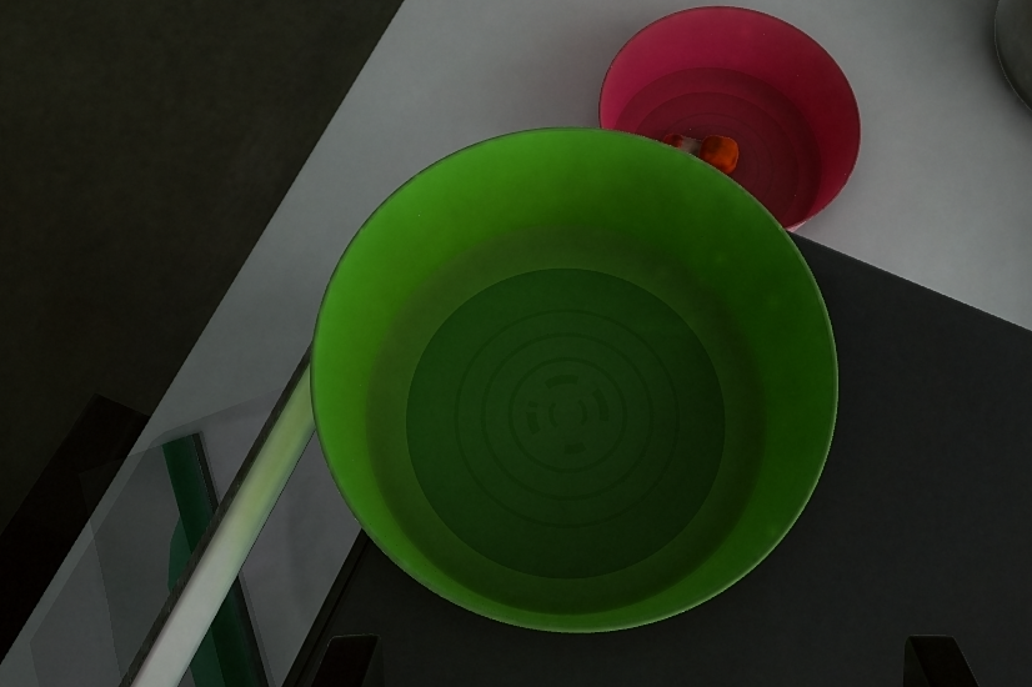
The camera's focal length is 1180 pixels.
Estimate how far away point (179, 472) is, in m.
0.494
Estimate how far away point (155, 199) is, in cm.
134.8
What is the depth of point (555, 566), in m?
0.294
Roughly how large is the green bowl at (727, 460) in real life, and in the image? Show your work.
True size ≈ 12.1 cm
Edge pixels: (309, 379), (838, 379)
Size in pixels = 838 − 309 = 529 px
